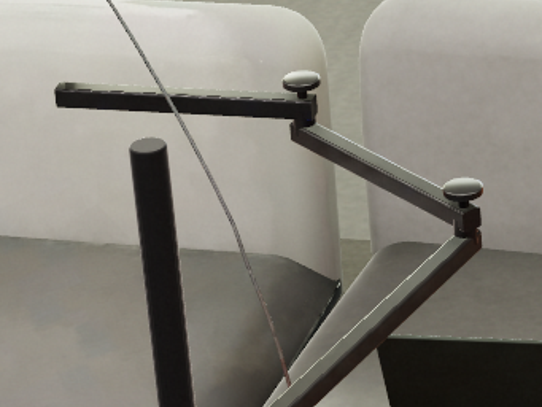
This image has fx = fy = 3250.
Need to know how much deeper the surface at (286, 350) is than the surface at (92, 88). Answer in metres. Digits only.
1.21
Need to know how much deeper the surface at (23, 15) is than the surface at (414, 388). Answer in metres. Digits only.
0.63
Say the depth of the surface at (409, 113). Answer in metres. Digits only.
4.49
How far apart are the surface at (236, 59) and the surface at (286, 350) in real space, point to point? Answer in metres. Digits only.
0.41
How far does the surface at (32, 374) sit from the surface at (92, 88)? Answer in metres. Digits only.
1.17
What's the as-the-crow-flies distance from the surface at (414, 388) to the surface at (409, 113)? Answer in metres. Digits only.
0.64
What depth does the camera see the surface at (236, 59) at? Answer in metres. Digits only.
4.48
Give me the depth of the surface at (32, 374). Answer in metres. Digits only.
4.32
